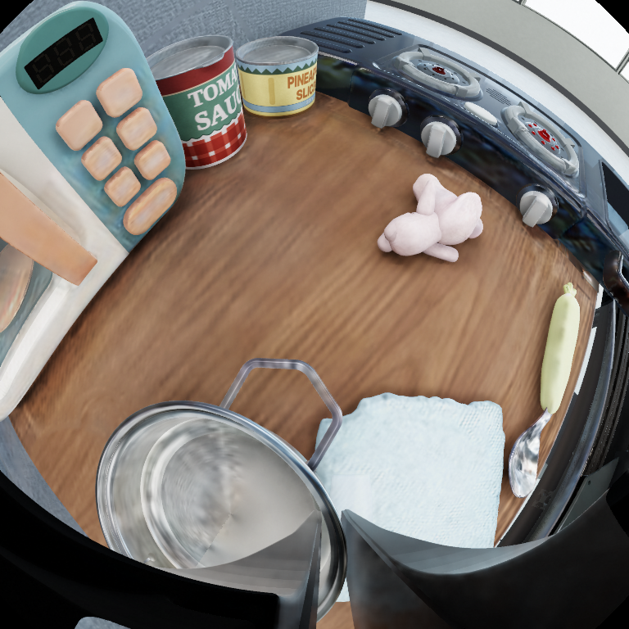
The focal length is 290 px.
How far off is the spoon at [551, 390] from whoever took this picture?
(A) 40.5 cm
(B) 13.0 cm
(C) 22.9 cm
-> (B) 13.0 cm
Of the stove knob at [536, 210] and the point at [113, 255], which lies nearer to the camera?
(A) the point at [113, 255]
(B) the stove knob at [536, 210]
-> (A) the point at [113, 255]
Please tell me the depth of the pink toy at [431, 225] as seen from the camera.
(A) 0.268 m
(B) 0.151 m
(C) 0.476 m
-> (B) 0.151 m
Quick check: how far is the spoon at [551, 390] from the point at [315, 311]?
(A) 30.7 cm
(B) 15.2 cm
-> (B) 15.2 cm
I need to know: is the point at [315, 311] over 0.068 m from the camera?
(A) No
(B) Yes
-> (B) Yes
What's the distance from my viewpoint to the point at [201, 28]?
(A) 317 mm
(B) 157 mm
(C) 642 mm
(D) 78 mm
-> (B) 157 mm
